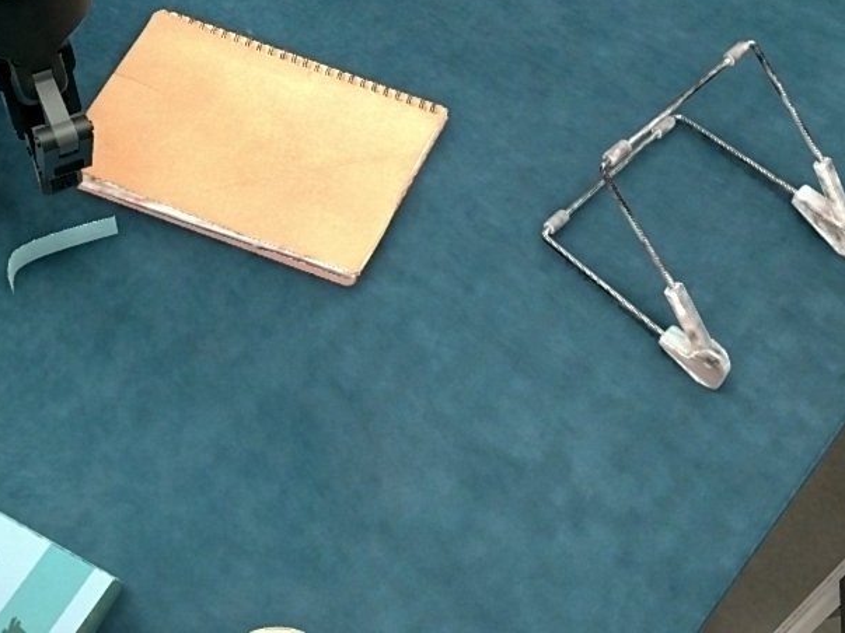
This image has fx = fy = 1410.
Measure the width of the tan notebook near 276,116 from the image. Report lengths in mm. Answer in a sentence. The tan notebook near 276,116 is approximately 208 millimetres in width.
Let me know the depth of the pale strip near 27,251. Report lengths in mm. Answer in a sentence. The estimated depth of the pale strip near 27,251 from the camera is 845 millimetres.
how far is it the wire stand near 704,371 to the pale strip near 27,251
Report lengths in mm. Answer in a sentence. The Euclidean distance from the wire stand near 704,371 to the pale strip near 27,251 measures 413 millimetres.
